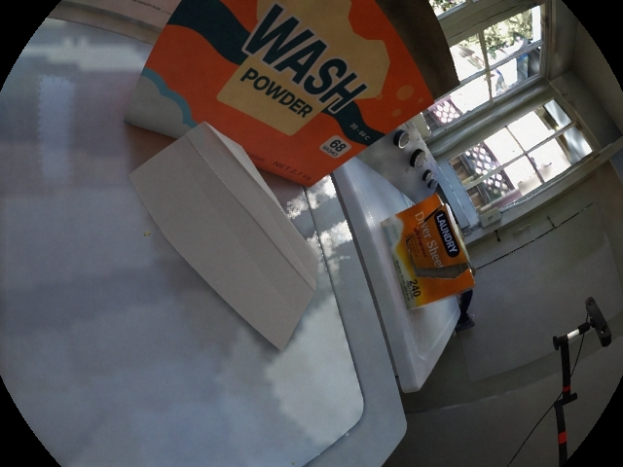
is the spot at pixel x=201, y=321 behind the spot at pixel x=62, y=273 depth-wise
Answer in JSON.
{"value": true}
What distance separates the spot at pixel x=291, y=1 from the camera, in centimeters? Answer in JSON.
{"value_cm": 9.0}
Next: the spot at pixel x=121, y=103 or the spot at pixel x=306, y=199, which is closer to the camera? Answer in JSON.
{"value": "spot at pixel x=121, y=103"}
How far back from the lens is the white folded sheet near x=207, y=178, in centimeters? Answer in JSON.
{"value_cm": 15.5}
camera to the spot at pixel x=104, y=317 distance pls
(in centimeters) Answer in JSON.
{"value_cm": 8.1}
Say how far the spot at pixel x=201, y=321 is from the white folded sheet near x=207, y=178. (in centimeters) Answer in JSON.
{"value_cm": 9.8}
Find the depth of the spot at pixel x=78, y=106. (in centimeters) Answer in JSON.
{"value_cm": 9.6}
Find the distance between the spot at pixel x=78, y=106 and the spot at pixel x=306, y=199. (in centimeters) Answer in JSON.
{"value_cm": 25.3}
